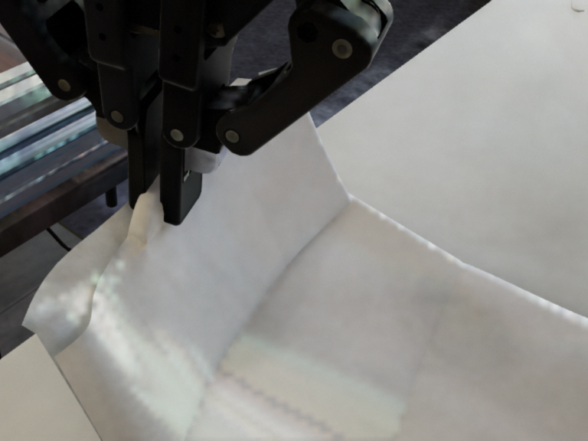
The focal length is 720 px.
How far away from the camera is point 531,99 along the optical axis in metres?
0.505

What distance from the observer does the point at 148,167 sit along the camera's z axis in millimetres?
244

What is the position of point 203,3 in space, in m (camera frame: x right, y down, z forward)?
(-0.024, -0.057, 0.188)

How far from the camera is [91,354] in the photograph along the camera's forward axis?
0.210 metres

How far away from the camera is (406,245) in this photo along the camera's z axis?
33.5 centimetres

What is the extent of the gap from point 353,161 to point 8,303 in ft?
3.762

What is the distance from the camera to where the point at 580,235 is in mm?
404

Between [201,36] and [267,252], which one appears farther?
[267,252]

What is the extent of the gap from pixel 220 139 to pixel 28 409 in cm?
14.4

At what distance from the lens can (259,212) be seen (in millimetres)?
302

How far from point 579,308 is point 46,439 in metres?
0.256

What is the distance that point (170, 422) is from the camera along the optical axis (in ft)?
0.783

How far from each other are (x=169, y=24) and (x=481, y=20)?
44.9cm

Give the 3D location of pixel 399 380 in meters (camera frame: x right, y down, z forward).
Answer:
(0.045, 0.069, 0.309)

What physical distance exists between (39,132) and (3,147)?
0.030 m

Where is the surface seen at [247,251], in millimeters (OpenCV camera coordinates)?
(-19, 13, 300)

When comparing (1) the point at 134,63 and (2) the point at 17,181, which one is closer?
(1) the point at 134,63

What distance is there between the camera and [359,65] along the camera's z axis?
187 mm

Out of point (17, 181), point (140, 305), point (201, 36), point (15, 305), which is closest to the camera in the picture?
point (201, 36)

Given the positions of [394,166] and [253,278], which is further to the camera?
[394,166]

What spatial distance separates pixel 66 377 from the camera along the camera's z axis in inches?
8.16

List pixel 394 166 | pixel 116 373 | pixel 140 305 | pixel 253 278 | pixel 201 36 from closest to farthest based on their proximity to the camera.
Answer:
1. pixel 201 36
2. pixel 116 373
3. pixel 140 305
4. pixel 253 278
5. pixel 394 166

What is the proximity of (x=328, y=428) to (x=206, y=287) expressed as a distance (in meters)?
0.073
